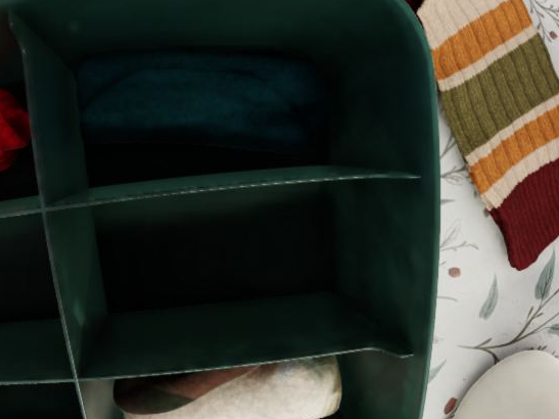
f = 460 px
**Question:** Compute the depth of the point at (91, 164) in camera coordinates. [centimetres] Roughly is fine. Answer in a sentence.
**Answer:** I'd estimate 19 cm.

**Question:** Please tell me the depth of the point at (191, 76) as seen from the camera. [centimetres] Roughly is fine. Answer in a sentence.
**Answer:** That's 16 cm.

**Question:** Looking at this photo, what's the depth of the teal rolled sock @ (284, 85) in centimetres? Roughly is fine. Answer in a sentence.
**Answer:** The teal rolled sock @ (284, 85) sits about 17 cm away.

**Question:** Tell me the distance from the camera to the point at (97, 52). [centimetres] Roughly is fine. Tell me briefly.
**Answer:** Roughly 16 cm from the viewpoint.

